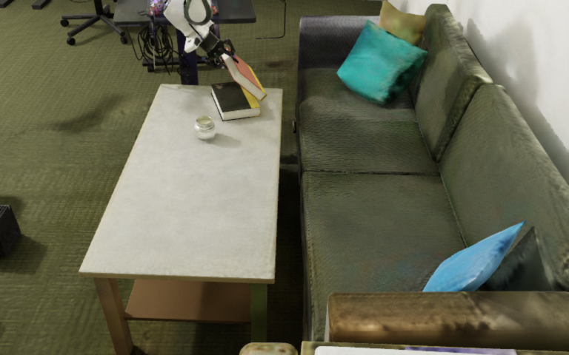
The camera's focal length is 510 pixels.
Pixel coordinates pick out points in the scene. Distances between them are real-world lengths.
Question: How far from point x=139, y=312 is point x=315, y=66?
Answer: 1.52 metres

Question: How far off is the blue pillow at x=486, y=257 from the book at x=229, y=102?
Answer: 1.24 metres

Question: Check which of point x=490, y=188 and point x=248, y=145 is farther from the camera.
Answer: point x=248, y=145

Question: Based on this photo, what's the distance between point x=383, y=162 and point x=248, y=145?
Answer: 0.53 metres

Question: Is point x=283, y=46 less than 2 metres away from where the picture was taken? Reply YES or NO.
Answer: NO

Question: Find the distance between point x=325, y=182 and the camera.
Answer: 1.89 metres

